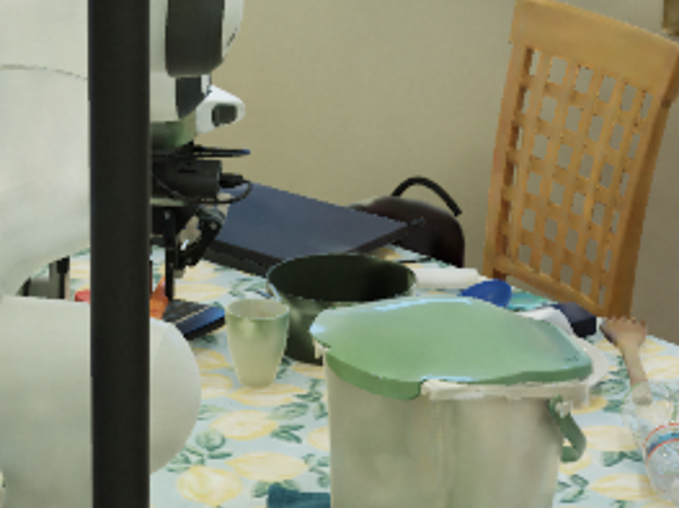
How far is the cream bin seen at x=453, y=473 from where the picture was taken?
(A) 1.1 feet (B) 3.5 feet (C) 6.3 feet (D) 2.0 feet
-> (C)
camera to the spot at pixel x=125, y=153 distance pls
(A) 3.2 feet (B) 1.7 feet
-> (A)
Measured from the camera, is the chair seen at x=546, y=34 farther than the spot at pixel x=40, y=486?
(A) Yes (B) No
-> (A)
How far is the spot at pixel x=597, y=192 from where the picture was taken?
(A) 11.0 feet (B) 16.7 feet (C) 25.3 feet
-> (A)
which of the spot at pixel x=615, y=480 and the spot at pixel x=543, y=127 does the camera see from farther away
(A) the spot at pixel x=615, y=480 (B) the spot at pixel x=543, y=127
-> (B)
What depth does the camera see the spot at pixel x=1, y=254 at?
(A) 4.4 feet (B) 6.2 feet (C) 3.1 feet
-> (A)
